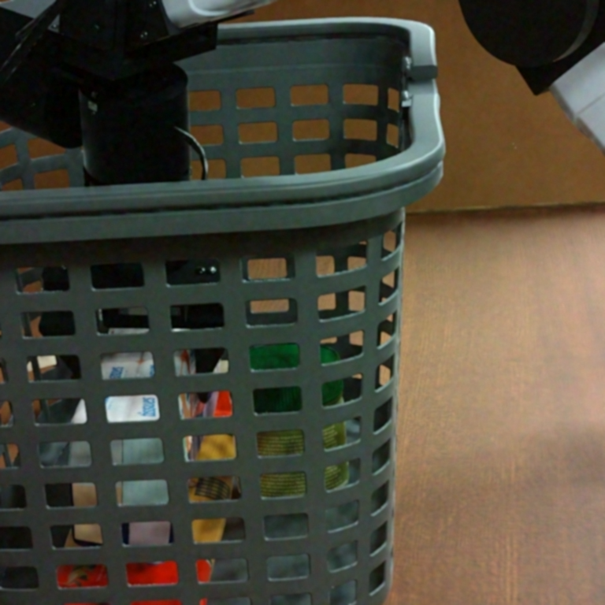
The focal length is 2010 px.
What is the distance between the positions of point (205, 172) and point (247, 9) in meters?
0.09

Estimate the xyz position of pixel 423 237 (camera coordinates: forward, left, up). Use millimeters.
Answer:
(1824, -110, 59)

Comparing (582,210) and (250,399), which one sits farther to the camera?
(582,210)

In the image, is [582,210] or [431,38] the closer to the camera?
[431,38]

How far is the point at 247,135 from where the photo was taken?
1.89 m

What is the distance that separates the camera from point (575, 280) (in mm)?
1666

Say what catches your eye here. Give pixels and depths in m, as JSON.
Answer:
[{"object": "grey plastic basket", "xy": [187, 221], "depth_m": 0.897}]

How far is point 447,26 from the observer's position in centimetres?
184.2

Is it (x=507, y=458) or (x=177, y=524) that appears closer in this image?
(x=177, y=524)

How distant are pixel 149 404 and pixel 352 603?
14.9 centimetres

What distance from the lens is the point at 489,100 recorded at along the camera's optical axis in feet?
6.11

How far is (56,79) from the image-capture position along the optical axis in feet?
3.46

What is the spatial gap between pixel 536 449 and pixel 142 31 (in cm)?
46.1

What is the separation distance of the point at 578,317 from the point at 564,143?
34.1 centimetres

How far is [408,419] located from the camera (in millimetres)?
1384

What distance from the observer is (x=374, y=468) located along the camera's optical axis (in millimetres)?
1230

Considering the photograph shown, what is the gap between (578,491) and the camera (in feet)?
4.08

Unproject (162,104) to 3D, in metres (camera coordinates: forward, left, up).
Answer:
(1.026, 0.071, 0.101)
